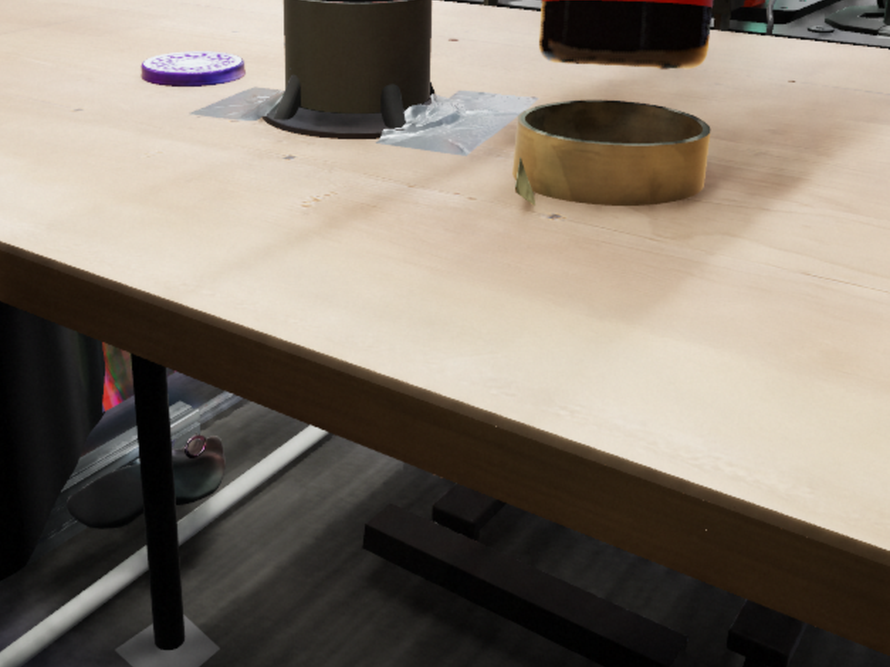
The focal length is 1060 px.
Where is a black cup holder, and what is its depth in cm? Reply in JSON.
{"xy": [352, 54], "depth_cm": 53.6}
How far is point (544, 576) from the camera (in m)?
1.356
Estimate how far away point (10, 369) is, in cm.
122.0
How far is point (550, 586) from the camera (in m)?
1.337
